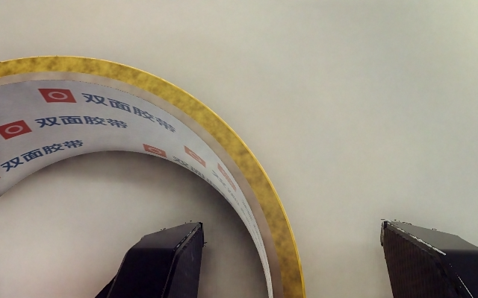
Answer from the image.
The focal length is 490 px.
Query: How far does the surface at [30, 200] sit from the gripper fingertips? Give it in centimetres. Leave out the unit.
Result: 6.4
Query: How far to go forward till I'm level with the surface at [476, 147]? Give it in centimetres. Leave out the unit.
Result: 2.5
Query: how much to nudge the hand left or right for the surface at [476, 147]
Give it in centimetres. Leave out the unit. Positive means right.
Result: 4.8
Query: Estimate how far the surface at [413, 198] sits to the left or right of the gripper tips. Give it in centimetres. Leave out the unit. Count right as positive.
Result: 3.1
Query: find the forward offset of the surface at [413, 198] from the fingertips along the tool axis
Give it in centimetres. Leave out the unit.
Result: 1.6
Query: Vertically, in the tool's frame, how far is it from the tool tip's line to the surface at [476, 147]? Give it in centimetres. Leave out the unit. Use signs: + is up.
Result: 0.9
